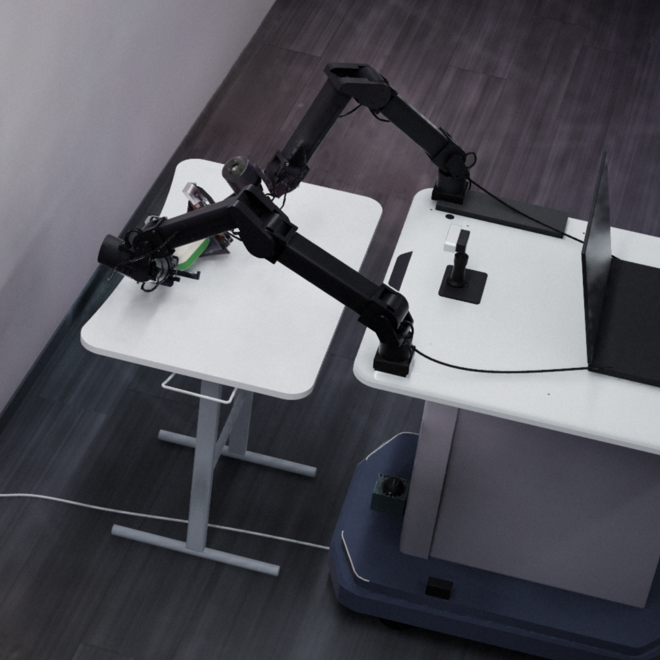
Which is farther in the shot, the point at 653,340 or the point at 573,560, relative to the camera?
the point at 573,560

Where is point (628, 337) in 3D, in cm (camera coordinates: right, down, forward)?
(57.8, 1.5, 364.7)

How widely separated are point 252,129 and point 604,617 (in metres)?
2.17

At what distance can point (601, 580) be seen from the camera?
393.5 centimetres

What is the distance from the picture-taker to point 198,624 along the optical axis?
396.7 centimetres

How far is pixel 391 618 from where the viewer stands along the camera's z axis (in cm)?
395.8

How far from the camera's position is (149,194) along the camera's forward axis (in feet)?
16.87

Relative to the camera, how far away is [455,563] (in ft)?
13.13

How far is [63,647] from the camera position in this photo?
3.87 m

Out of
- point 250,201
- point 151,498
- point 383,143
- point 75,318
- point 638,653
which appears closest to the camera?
point 250,201

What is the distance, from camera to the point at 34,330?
4.44 metres

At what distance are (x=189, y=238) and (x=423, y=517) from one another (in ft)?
2.72

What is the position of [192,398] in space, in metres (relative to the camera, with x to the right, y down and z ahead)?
(-0.332, 0.166, 4.548)

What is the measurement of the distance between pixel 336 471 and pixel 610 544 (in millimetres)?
778

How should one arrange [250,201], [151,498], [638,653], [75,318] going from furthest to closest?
[75,318] → [151,498] → [638,653] → [250,201]

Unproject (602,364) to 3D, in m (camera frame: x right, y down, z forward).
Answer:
(0.516, 0.065, 3.568)

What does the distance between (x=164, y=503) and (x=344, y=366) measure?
0.69 m

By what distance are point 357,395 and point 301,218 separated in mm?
732

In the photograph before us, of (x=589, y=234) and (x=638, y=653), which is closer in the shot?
(x=589, y=234)

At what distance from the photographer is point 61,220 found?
442.7 cm

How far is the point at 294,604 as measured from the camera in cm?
404.4

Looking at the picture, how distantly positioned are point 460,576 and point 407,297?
0.66 metres

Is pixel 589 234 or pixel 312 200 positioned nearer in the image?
pixel 589 234
